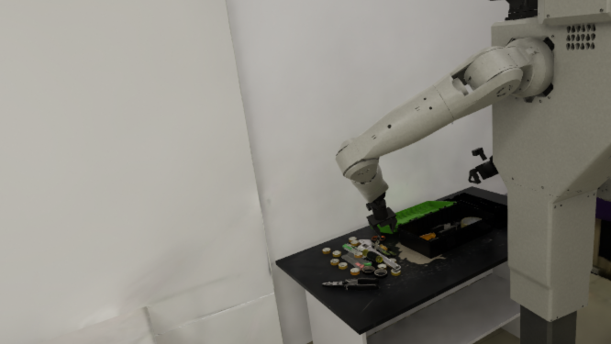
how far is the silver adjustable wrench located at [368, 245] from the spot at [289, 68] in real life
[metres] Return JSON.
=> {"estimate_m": 0.81}
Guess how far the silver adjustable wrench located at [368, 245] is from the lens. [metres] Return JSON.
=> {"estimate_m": 1.94}
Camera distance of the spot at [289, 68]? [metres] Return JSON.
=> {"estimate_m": 1.81}
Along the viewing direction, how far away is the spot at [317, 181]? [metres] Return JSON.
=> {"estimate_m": 1.98}
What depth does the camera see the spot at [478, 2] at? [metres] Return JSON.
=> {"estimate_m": 2.26}
